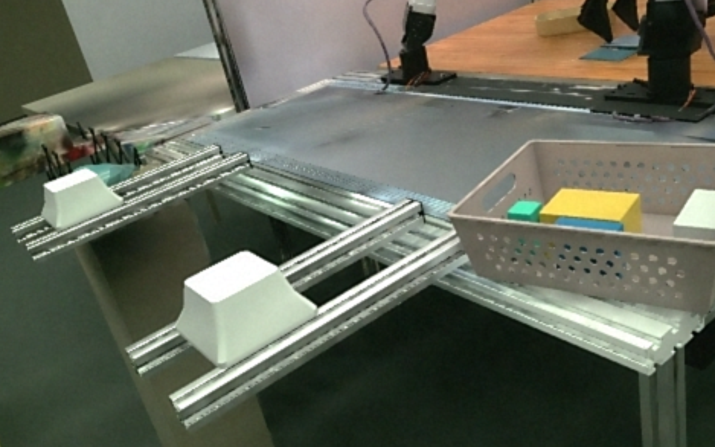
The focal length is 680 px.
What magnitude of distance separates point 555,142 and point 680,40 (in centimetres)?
38.3

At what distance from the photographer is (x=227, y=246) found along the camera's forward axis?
2875 millimetres

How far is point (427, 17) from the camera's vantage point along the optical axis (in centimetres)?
148.5

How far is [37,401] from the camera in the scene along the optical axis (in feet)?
6.966

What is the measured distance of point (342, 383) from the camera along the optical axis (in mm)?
1872

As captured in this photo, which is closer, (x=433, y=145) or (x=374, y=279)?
(x=374, y=279)

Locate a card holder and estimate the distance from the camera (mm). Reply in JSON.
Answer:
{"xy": [628, 41], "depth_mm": 1438}

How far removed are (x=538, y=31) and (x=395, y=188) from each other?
0.867 meters

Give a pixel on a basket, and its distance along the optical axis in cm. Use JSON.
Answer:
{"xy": [540, 164], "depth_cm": 84.7}

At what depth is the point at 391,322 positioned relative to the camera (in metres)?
2.089

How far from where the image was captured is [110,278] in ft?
4.218

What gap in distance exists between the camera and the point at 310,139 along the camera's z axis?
1.342 meters

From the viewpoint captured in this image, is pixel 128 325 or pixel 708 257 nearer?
pixel 708 257

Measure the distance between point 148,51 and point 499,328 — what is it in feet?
6.034

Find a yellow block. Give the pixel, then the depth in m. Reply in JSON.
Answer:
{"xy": [599, 206], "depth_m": 0.704}

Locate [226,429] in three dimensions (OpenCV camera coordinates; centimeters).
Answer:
(-29.3, 46.0, 152.0)

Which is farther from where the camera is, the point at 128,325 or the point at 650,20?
the point at 128,325

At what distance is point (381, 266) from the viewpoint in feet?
7.949

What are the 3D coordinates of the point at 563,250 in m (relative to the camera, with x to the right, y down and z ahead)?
(0.196, 0.026, 0.653)

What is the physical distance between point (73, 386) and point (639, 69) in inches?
73.08
